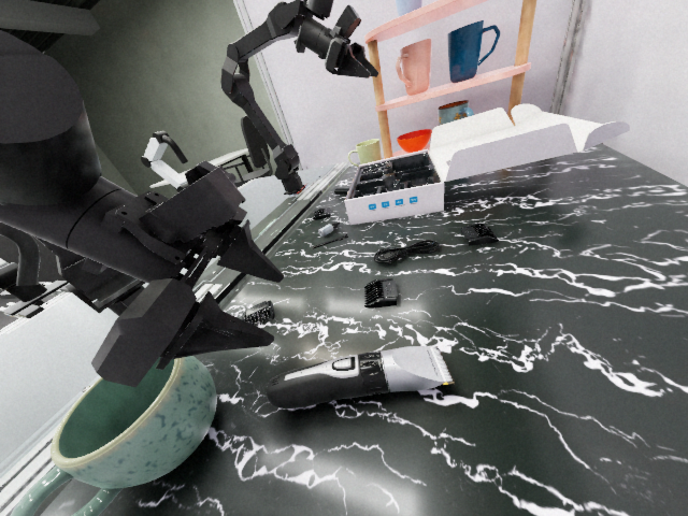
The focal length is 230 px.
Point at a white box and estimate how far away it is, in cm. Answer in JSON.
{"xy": [450, 154], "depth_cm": 57.0}
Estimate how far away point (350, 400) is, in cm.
23.3
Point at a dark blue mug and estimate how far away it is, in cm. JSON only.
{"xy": [472, 34], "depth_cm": 57.5}
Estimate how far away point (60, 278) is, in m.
1.262
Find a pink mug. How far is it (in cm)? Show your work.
Location: (417, 65)
Edges: (395, 67), (431, 67)
Size in the image = 431 - 395 = 36 px
True size ≈ 10.4 cm
Distance from the camera = focal length * true size / size in the image = 230 * 10.4 / 36 = 66.4 cm
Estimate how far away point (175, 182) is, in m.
1.042
